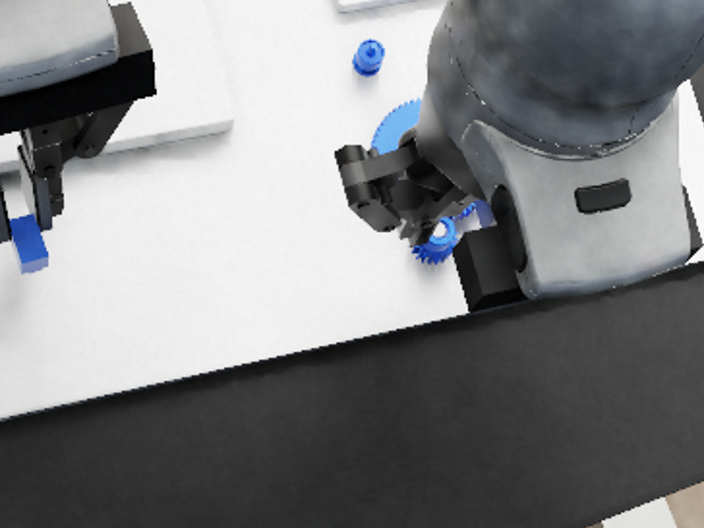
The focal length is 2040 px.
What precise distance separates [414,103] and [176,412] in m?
0.19

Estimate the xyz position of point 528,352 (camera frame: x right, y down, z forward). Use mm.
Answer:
(85, 43, 977)

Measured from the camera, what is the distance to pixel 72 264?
950mm

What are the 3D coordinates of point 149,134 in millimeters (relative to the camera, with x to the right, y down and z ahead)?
(-92, -59, 959)

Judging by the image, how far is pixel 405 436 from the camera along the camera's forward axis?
0.96 meters

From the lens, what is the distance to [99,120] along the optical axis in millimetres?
875

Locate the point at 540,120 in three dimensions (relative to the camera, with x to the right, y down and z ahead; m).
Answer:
(0.066, -0.050, 0.710)

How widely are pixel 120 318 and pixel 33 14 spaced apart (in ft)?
0.81

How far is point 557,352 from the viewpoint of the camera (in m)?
0.98

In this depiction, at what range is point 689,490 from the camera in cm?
180.6

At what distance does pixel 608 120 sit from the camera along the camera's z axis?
0.71m

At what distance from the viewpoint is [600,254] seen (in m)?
0.74

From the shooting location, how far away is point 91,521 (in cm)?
92.4

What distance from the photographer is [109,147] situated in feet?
3.15
